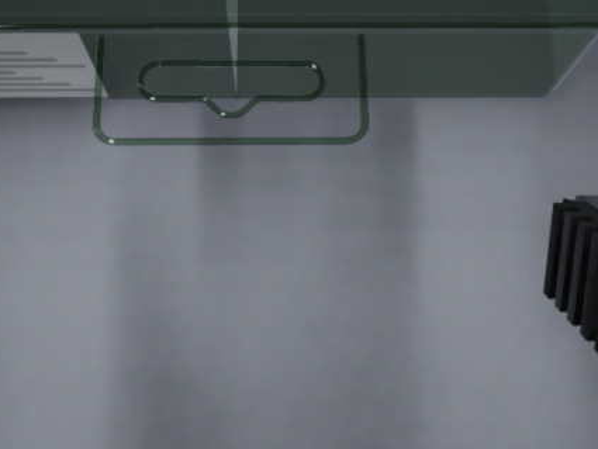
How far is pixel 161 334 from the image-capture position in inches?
5.51

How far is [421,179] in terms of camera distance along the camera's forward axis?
0.15m

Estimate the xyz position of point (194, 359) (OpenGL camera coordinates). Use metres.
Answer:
(-0.019, -0.024, -0.139)

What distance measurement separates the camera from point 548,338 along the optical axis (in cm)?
14.2

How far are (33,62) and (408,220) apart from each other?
0.07 m

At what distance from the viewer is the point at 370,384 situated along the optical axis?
13.9 centimetres

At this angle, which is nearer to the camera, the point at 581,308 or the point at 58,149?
the point at 581,308

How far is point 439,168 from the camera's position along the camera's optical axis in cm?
15.1

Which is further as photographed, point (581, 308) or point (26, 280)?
point (26, 280)

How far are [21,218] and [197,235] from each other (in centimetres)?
3.3

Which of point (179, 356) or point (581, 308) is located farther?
point (179, 356)

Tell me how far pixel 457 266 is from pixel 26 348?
8.1 cm

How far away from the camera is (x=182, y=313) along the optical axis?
0.463ft

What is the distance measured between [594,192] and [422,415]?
0.180 ft

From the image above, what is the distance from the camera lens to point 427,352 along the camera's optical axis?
0.14m

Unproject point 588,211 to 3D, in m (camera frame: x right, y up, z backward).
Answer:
(0.034, 0.001, -0.092)

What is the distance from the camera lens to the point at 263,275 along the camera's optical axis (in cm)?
14.4

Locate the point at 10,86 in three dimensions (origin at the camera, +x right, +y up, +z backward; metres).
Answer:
(-0.054, 0.026, -0.143)

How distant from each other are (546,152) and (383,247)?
0.04 m

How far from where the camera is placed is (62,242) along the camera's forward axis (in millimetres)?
144

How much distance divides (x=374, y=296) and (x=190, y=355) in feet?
0.12
